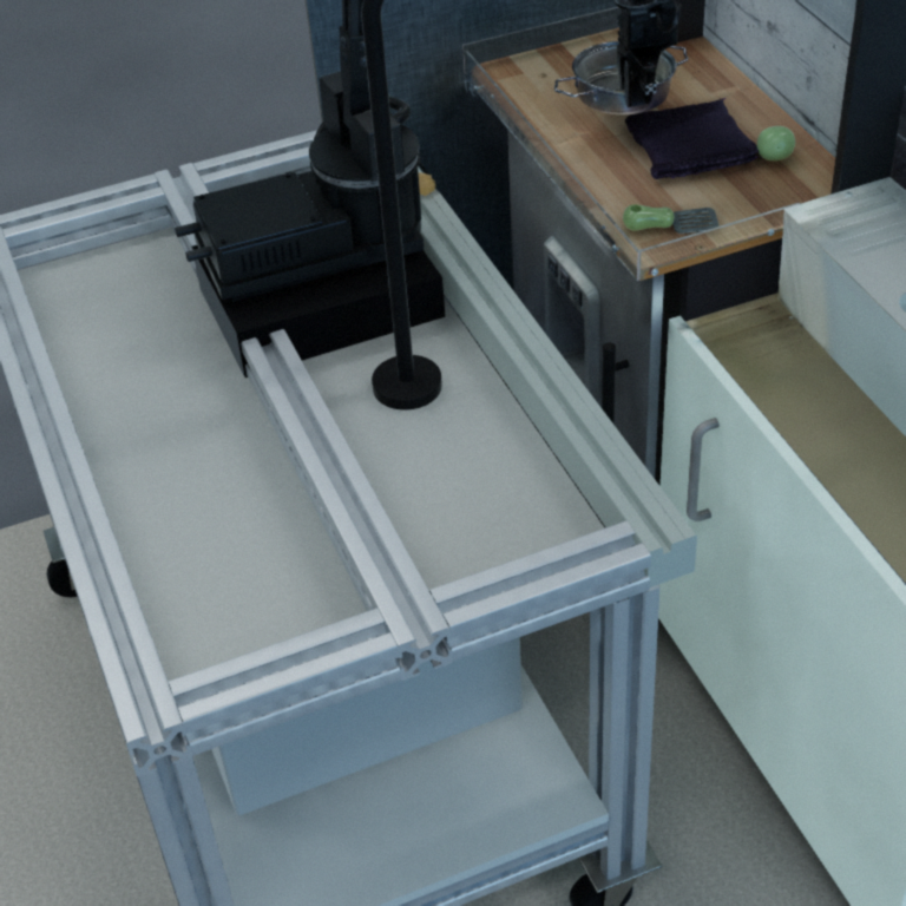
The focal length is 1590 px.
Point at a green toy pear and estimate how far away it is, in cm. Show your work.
Pixel: (776, 146)
Edges: (757, 143), (794, 143)
Apparent size = 794 - 757 = 37 px
Real size ≈ 3.4 cm
Depth = focal length × real size / apparent size = 1590 × 3.4 / 37 = 146.1 cm
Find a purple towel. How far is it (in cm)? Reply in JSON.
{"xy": [717, 144], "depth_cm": 150.3}
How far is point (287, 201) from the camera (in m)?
1.388
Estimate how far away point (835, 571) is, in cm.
129.1
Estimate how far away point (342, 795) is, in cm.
139.4
